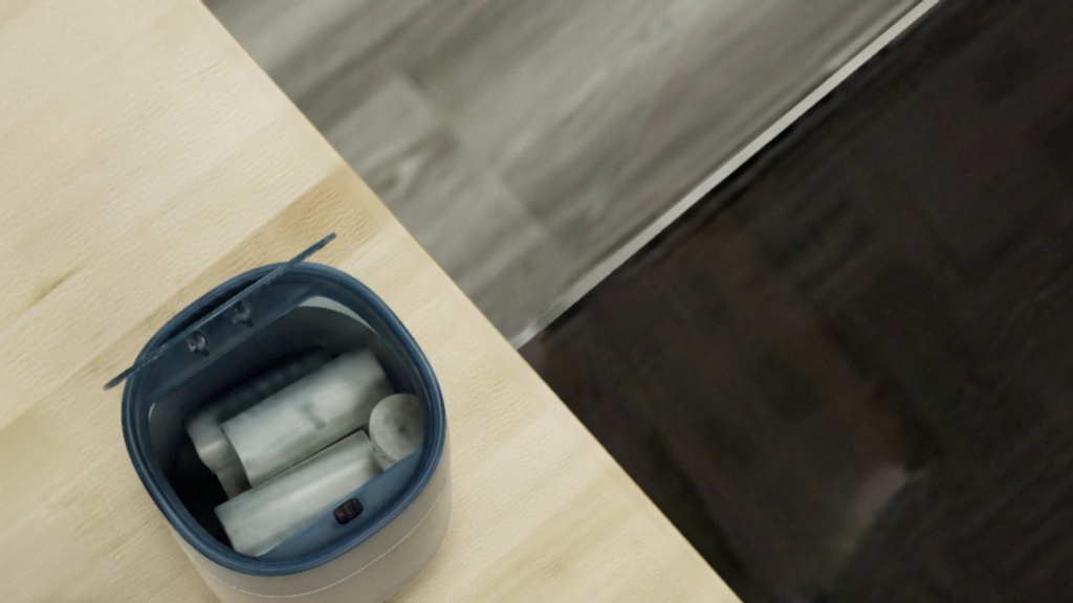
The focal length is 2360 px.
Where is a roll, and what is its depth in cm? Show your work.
Position in the image: (355, 392)
Edges: (235, 457), (384, 371)
Span in pixels = sqrt((384 - 235)^2 + (457 - 371)^2) = 172 px
Actual span: about 8.1 cm
Depth = focal length * actual span / span in pixels = 2360 * 8.1 / 172 = 111.1 cm
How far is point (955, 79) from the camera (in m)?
2.172
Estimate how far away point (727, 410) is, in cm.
206.8
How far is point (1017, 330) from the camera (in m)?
2.093
